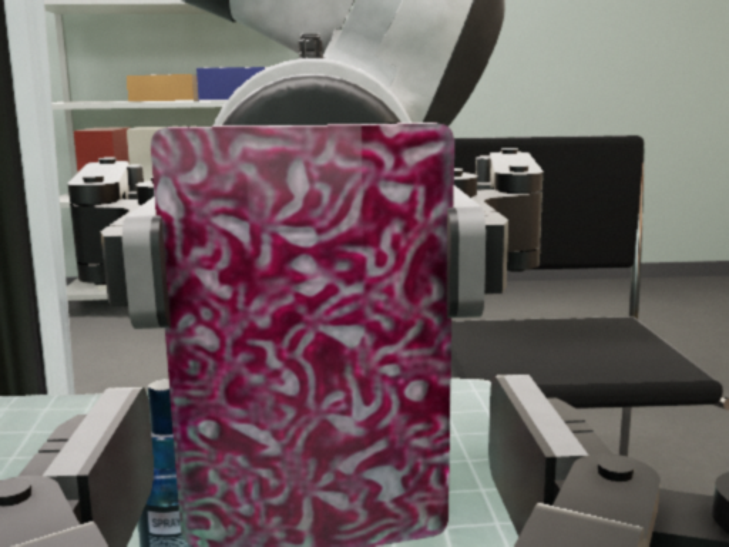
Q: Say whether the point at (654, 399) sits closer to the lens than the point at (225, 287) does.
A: No
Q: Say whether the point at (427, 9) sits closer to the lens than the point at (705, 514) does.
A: No
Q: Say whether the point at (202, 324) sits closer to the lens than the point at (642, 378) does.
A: Yes
